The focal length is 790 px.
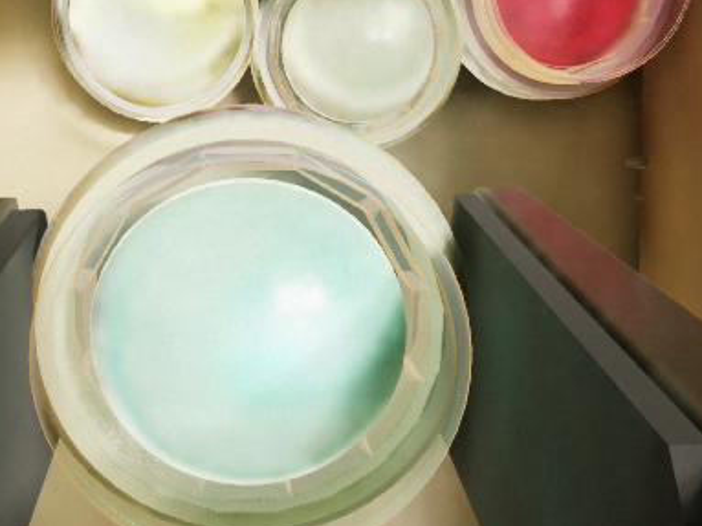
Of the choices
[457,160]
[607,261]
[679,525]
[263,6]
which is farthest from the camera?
[457,160]

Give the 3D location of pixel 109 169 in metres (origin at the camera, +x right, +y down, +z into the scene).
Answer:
(-0.020, -0.008, 0.063)

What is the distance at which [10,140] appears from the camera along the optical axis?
0.15m

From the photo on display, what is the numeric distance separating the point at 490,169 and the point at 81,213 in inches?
4.49

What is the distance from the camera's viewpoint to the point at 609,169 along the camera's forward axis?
0.554 ft

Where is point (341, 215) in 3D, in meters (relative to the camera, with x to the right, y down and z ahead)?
(-0.001, -0.004, 0.066)

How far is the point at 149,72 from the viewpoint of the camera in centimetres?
13.5

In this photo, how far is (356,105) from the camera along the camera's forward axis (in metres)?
0.14

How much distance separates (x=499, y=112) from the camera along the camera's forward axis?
163 mm

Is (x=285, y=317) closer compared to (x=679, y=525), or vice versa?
(x=679, y=525)

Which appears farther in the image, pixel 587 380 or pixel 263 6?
pixel 263 6

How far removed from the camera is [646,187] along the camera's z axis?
0.17 m

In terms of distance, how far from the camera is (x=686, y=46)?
0.15 metres

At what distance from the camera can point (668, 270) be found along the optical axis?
164 millimetres

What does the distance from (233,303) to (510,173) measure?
0.12m

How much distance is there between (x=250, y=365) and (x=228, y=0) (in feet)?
0.31

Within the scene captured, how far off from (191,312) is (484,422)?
0.083 feet
